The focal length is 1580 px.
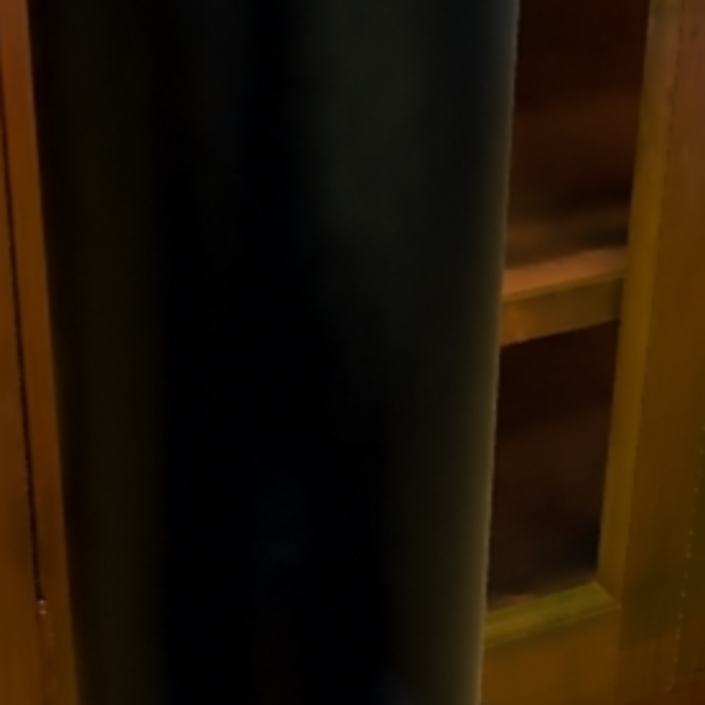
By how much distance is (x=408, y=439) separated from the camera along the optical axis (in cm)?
12.1

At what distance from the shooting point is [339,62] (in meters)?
0.104

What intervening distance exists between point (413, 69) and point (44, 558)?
84.9 cm

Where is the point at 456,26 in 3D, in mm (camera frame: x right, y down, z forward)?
(7, -22, 108)

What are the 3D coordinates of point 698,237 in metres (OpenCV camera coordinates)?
(0.224, -0.075, 1.030)

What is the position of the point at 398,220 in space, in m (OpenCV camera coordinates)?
(0.003, -0.009, 0.112)

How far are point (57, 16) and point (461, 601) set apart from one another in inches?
2.35

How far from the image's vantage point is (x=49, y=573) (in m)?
0.931

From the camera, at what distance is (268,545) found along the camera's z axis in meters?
0.122

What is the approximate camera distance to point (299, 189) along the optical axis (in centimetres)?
10.8

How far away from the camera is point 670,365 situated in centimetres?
107.2

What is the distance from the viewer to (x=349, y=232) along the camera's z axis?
11.0cm

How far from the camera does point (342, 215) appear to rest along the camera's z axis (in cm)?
11.0

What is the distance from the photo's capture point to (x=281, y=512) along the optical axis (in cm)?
12.1

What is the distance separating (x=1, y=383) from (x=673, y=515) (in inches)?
20.22
